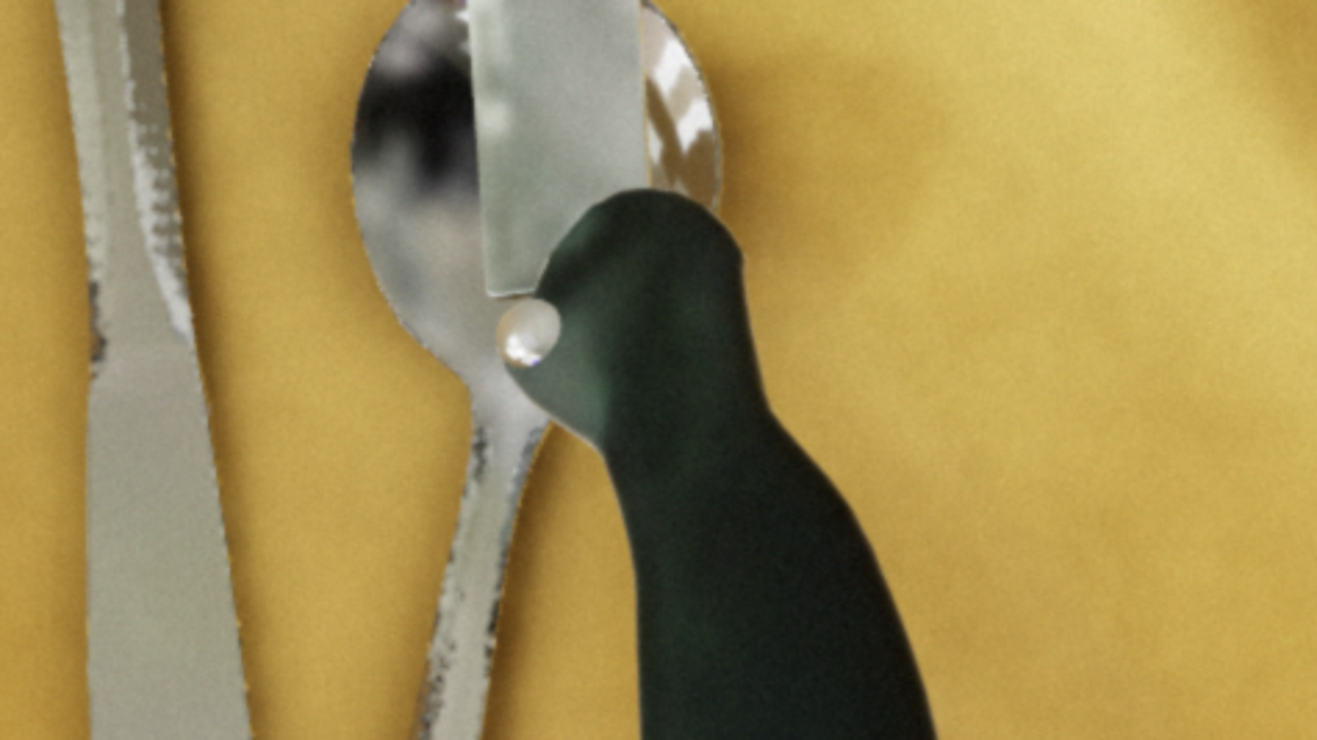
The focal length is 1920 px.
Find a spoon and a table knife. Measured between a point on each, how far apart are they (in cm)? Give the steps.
Spoon: pixel (420, 234), depth ~ 21.9 cm
Table knife: pixel (148, 583), depth ~ 21.2 cm
Gap in the image plane ~ 4.9 cm
Depth gap = 21.9 - 21.2 = 0.7 cm
Total distance = sqrt(gap in the image plane**2 + depth gap**2) = sqrt(4.9**2 + 0.7**2) = 4.9 cm
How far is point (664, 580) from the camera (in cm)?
14.4
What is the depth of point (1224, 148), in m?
0.227
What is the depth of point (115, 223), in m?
0.219
